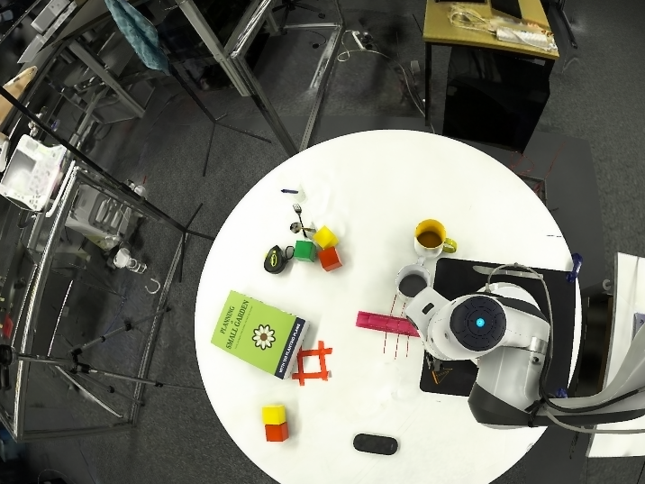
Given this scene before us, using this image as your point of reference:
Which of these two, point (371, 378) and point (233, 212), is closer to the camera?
point (371, 378)

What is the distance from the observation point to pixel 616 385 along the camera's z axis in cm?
24.8

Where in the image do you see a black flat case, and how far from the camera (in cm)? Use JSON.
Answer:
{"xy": [367, 440], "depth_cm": 76.7}

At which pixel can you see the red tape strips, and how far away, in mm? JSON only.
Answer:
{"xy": [319, 352], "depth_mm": 887}

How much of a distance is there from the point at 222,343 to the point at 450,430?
0.686 meters

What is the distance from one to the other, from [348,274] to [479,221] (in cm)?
41.5

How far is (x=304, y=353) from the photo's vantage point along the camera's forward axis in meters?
0.896

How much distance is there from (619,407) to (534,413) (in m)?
0.111

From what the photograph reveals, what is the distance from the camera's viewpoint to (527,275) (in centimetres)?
79.7

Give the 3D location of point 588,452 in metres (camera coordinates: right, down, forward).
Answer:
(0.735, 0.585, 0.574)

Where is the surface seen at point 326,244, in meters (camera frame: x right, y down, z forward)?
(0.011, 0.008, 0.929)

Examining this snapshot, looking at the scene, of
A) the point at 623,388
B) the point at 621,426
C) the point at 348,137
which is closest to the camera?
the point at 623,388

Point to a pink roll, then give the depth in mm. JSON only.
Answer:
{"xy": [395, 325], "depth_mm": 831}

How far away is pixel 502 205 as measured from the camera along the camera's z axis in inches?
34.71

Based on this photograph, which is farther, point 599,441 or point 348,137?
point 348,137

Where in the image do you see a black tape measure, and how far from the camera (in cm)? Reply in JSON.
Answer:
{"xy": [279, 263], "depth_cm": 96.3}

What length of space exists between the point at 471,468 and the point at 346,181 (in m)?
0.927

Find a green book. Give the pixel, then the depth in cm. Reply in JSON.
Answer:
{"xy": [277, 344], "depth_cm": 87.7}

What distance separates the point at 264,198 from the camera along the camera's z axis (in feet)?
3.579

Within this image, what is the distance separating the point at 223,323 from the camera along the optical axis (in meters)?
0.935

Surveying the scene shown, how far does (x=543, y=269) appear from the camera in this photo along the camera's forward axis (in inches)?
31.14

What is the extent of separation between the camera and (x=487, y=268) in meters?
0.836
